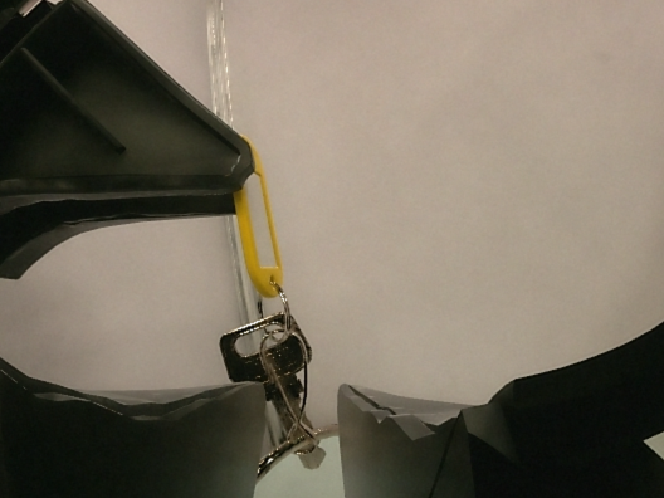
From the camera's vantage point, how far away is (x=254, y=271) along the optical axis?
93mm

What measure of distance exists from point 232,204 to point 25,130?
7.3cm

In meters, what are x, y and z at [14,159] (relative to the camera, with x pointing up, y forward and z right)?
(0.027, 0.083, -0.097)

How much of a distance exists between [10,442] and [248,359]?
0.089 metres

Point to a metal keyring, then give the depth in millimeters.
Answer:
(316,433), 99 millimeters

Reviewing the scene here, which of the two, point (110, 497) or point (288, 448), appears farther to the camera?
point (288, 448)

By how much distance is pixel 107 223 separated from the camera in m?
0.116

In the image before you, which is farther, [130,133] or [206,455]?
[130,133]

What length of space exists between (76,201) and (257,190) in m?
0.069

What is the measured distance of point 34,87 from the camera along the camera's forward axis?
0.272ft

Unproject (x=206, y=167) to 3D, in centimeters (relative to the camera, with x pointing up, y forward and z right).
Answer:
(2.1, 9.0, -3.2)

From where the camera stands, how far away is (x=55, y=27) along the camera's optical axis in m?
0.075

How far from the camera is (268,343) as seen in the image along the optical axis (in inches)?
22.66

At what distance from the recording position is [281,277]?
0.109 metres

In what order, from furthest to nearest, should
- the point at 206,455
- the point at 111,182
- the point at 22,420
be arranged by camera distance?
the point at 111,182
the point at 206,455
the point at 22,420

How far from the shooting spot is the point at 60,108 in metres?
0.087

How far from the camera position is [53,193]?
7.8 centimetres

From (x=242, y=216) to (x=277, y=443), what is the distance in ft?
1.809
